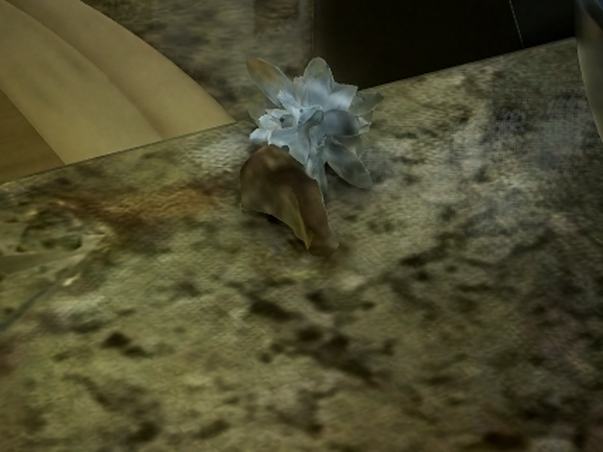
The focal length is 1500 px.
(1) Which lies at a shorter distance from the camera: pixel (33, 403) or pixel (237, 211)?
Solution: pixel (33, 403)
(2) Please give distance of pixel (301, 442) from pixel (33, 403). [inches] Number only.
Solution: 2.1
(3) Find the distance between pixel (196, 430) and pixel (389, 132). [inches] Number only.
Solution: 5.0
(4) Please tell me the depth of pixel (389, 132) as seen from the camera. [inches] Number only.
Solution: 15.3
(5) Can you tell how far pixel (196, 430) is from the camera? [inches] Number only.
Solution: 11.3
